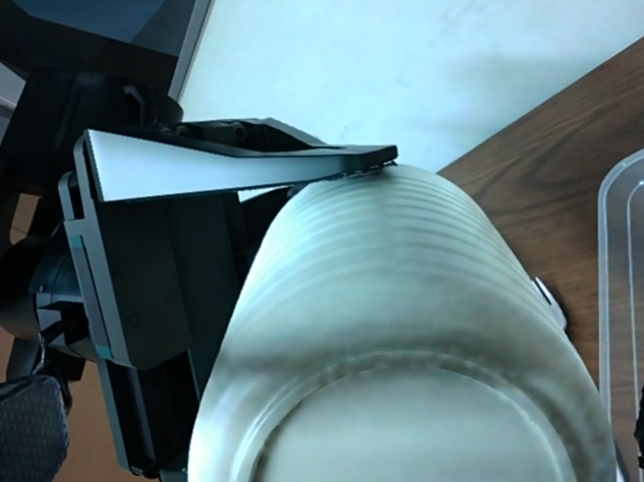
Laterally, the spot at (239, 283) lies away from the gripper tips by 2 inches to the left.
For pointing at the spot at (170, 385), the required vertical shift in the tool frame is down.
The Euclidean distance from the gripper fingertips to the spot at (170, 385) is 5 inches.
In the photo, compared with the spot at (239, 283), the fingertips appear lower.
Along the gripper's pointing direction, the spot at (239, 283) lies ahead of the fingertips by 4 inches.
